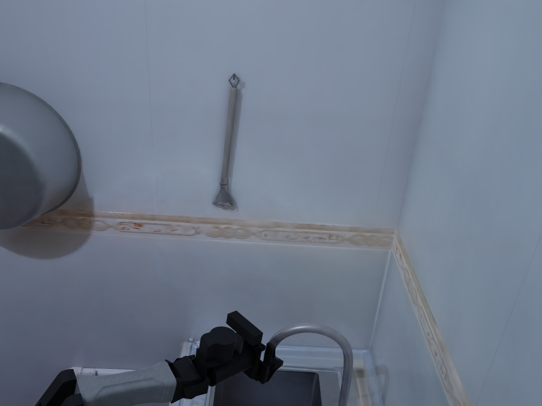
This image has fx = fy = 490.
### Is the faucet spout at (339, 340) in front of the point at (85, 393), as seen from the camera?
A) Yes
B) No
B

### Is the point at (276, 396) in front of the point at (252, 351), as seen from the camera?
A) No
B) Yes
A

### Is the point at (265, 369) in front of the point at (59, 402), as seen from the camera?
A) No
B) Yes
A

